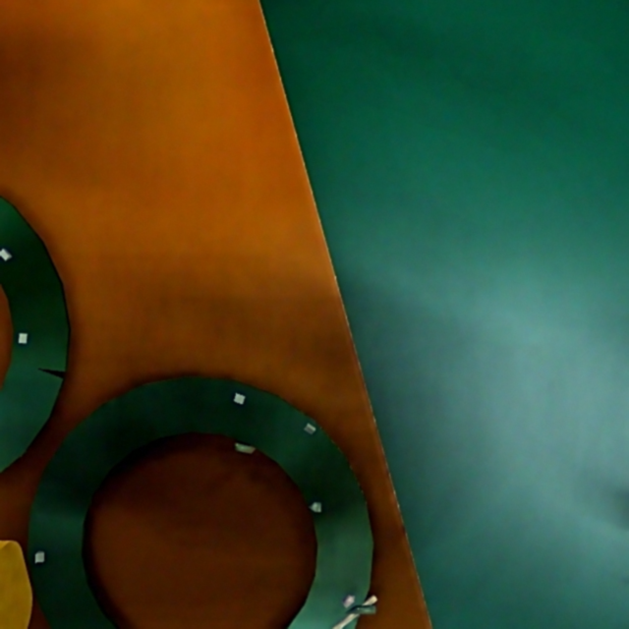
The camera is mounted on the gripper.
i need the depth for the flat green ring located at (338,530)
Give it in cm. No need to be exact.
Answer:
That's 12 cm.
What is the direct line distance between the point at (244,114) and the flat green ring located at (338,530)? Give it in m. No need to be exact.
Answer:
Close to 0.08 m.
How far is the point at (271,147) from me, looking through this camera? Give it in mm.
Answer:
It's 124 mm away.
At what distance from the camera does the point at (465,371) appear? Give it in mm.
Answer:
Estimated at 189 mm.
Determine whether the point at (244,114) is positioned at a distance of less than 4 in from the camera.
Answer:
No
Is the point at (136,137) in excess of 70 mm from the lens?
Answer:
Yes
